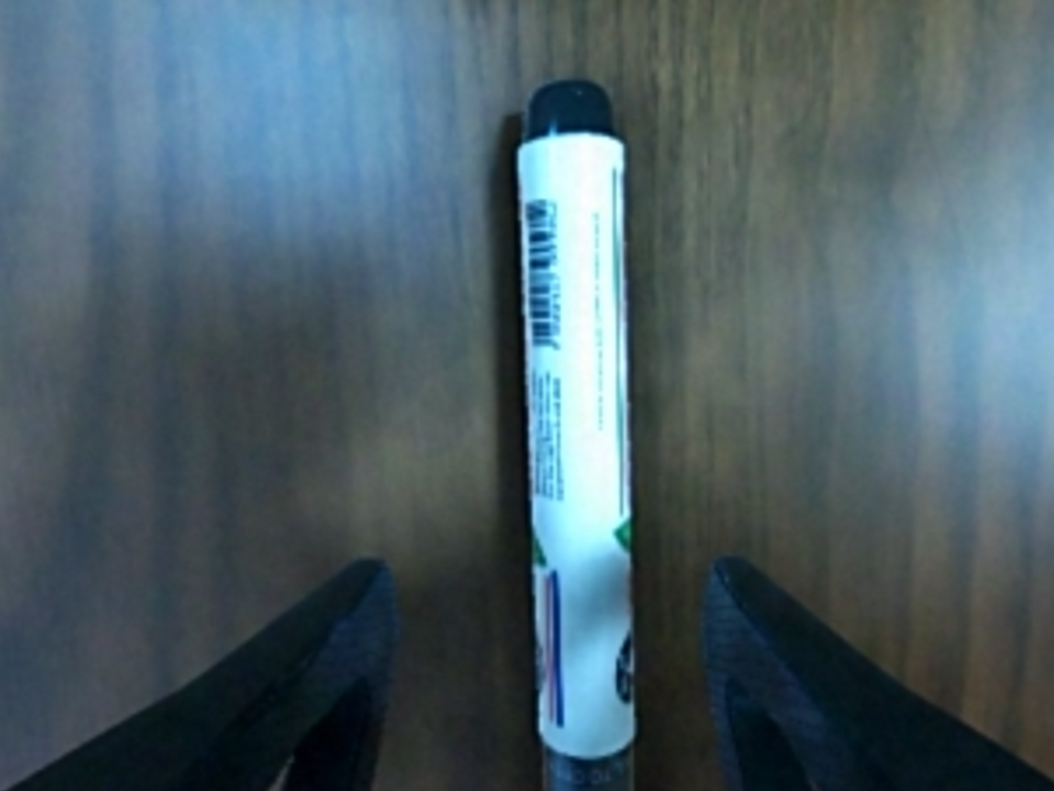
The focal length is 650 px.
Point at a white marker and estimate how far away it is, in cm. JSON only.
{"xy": [569, 232], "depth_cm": 9.4}
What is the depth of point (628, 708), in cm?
10.5
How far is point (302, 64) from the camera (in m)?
0.115
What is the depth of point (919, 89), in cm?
9.8
